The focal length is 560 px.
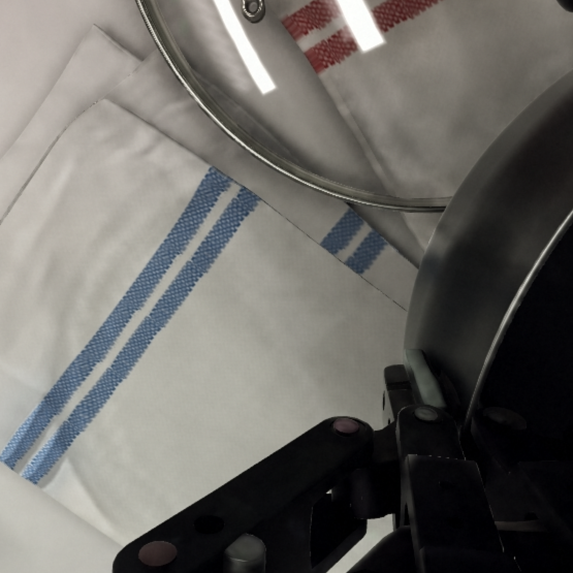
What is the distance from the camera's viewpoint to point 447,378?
141 millimetres

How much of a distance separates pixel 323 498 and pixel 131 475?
0.626 feet

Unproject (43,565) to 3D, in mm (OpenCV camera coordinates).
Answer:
(-135, 155, 312)

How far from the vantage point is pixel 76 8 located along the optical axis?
0.233 m

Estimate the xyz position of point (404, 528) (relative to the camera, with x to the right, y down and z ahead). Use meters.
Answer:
(0.019, 0.039, 0.090)

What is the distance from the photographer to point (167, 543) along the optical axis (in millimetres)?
83

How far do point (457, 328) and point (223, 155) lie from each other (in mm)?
139

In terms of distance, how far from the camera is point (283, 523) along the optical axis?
9.5 cm

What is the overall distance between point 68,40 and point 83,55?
0.012m

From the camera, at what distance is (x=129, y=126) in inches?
9.27

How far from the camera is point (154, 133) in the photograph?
0.236 meters

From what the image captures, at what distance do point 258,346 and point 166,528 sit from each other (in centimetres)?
17.7

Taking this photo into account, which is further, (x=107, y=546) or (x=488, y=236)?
(x=107, y=546)

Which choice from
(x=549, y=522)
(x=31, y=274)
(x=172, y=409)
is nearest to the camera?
(x=549, y=522)

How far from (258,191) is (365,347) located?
0.288 ft

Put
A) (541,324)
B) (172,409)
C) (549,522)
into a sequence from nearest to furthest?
(549,522) < (541,324) < (172,409)

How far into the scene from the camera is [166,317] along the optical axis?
26.3 centimetres

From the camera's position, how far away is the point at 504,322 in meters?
0.115

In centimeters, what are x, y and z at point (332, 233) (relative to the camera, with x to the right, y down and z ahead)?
(2.1, -2.4, 24.9)

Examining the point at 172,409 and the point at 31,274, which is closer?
the point at 31,274

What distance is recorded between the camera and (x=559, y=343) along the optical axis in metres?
0.223

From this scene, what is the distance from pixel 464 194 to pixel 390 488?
0.096 metres

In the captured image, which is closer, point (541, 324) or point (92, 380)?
point (541, 324)
